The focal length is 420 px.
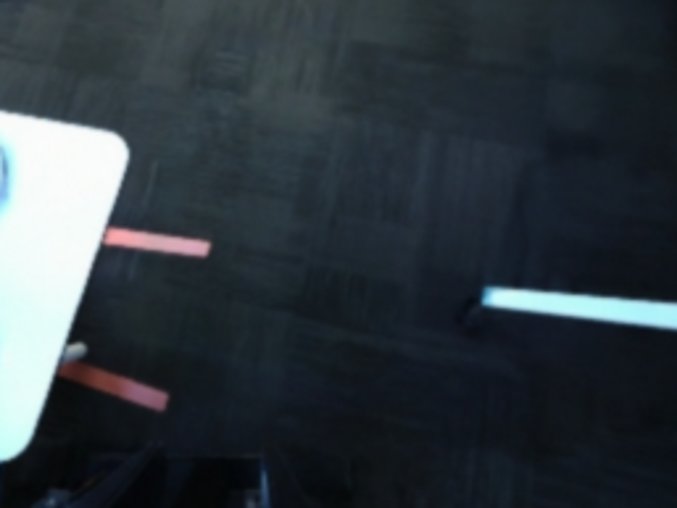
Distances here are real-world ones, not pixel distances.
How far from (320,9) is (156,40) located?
1.749 feet

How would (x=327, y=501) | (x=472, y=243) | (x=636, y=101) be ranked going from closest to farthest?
(x=327, y=501) < (x=472, y=243) < (x=636, y=101)

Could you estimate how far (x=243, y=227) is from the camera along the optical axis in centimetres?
114.7

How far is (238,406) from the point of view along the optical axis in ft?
3.42

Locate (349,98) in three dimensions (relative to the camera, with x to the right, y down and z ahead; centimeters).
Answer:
(0.7, -47.0, 129.5)

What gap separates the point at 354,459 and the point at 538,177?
36.27 inches

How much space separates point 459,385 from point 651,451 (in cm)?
46.2

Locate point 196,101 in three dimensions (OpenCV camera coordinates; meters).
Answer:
(-0.448, -0.466, 1.209)

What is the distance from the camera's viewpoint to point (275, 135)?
122.7 cm

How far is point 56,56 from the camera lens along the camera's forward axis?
3.818 feet

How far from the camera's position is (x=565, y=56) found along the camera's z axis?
1446 millimetres

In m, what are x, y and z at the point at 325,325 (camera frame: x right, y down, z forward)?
(-0.056, 0.186, 1.128)

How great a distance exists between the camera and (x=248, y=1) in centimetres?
132.0

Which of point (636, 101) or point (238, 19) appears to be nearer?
point (238, 19)

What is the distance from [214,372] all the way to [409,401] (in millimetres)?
496

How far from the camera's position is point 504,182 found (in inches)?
51.61

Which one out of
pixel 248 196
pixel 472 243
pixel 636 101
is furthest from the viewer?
pixel 636 101

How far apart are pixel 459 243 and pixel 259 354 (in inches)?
24.44

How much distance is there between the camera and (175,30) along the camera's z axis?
125.3cm

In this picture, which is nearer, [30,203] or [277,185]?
[30,203]

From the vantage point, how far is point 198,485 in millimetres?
757

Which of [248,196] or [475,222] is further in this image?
[475,222]

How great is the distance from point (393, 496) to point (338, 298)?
0.48 m
